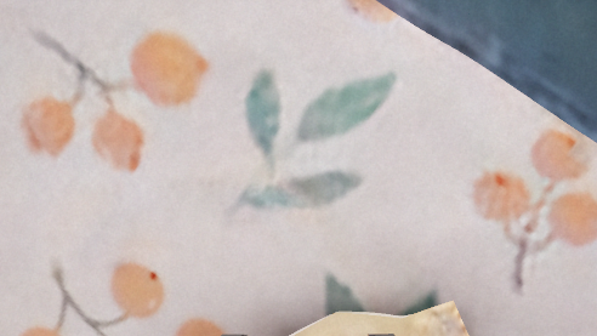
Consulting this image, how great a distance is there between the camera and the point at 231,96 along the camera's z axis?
0.213 m

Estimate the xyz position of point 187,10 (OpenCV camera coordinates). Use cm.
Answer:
(-4.1, -5.8, 21.2)

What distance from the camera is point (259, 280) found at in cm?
20.9

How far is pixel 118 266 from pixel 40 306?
0.032 metres

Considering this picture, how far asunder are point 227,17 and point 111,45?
4.5 centimetres

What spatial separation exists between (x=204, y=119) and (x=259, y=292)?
6.6 cm

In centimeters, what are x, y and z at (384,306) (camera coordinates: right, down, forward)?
(3.0, 4.9, 20.4)

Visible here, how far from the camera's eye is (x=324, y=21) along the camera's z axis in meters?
0.206

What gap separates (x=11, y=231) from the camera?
0.716 ft

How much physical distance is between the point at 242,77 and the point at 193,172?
0.039 meters

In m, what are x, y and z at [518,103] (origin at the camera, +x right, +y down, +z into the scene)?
(0.076, -0.022, 0.200)

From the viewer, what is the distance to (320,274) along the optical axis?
0.206m

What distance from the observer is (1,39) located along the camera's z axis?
0.221m

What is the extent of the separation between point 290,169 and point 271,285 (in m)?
0.042

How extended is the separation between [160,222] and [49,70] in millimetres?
71

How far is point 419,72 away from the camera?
0.203 meters

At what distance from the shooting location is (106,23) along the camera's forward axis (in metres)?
0.214

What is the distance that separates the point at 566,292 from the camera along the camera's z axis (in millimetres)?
202
